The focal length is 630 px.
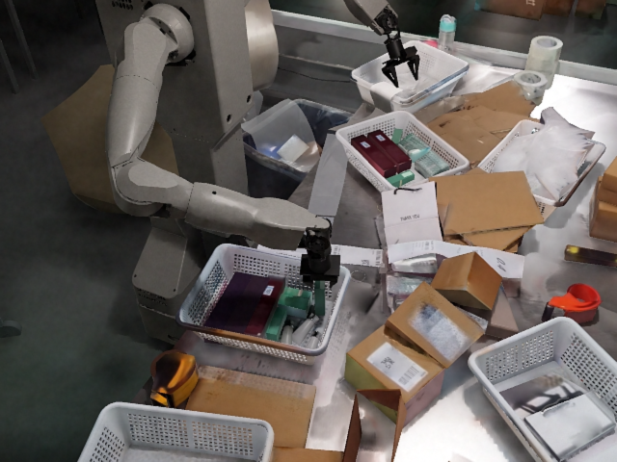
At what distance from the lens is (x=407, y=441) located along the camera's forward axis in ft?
4.84

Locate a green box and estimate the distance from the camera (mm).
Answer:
(317, 304), 1729 mm

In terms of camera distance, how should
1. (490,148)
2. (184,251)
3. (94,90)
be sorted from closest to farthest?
(490,148), (184,251), (94,90)

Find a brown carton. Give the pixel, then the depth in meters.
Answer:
(435,322), 1.532 meters

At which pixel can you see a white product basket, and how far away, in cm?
[229, 251], 182.1 cm

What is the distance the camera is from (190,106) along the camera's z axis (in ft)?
6.17

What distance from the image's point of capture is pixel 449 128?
229.0cm

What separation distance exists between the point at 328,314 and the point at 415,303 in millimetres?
302

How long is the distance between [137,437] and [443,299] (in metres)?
0.80

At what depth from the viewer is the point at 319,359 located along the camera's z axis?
1655mm

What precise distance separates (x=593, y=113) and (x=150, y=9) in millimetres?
1748

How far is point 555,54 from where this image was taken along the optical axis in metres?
2.52

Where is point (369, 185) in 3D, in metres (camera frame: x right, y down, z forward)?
(0.212, -0.159, 2.192)

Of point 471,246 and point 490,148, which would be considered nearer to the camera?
point 471,246

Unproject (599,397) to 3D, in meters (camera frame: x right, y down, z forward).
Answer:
(0.693, 0.397, 1.507)

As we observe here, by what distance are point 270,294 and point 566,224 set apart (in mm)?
984

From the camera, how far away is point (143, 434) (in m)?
1.47

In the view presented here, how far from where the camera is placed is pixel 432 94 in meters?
2.50

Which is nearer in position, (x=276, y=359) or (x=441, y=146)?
(x=276, y=359)

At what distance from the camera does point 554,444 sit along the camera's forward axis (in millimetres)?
1419

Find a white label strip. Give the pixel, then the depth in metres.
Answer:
(496, 257), 1.757 metres
